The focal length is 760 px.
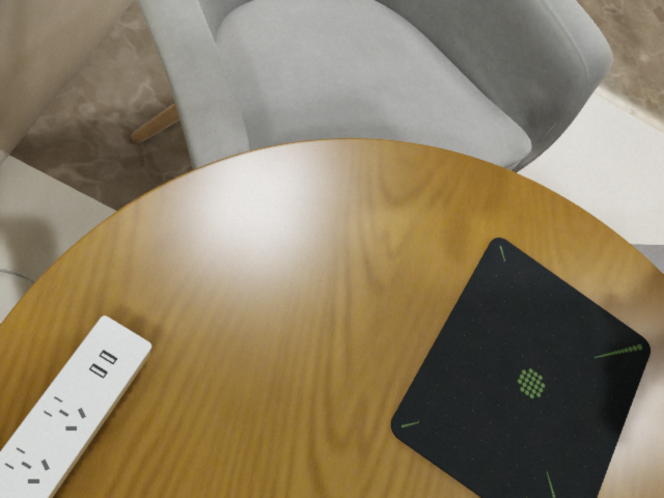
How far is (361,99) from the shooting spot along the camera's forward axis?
1.17 meters

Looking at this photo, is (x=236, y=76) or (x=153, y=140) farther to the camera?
(x=153, y=140)

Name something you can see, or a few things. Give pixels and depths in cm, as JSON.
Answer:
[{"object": "white power strip", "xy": [47, 426], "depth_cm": 56.2}]

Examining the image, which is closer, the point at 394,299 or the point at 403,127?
the point at 394,299

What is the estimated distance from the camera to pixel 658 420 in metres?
0.76

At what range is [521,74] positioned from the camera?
1261 mm

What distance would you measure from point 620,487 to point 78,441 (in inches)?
19.53

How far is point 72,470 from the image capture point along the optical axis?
1.919 ft

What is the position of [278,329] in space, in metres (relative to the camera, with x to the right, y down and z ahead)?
(-0.048, 0.073, 0.682)

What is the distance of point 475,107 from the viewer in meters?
1.24

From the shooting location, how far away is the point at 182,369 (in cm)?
64.2

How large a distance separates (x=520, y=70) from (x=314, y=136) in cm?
39.1

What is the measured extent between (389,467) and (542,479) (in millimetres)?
149

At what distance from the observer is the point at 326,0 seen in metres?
1.29

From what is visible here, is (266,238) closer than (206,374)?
No

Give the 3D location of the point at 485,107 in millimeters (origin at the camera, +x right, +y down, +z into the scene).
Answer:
(253, -234, 1250)

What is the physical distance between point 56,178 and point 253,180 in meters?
0.88

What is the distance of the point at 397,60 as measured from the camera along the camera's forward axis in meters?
1.25
